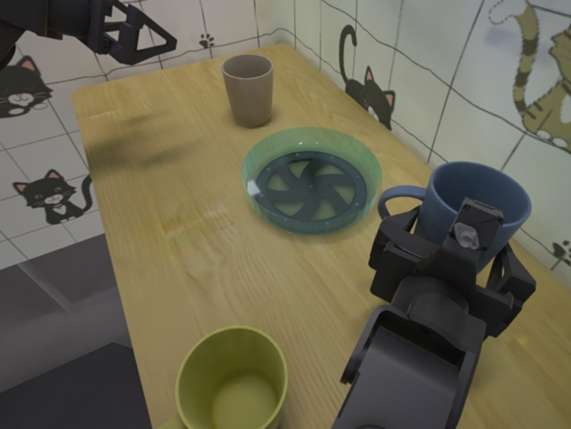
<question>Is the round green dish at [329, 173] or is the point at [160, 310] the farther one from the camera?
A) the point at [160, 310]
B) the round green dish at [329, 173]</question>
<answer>B</answer>
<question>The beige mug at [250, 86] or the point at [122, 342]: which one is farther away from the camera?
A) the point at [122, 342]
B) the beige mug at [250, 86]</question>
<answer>A</answer>
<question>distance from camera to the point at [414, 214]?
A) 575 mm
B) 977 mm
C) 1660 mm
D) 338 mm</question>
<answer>D</answer>
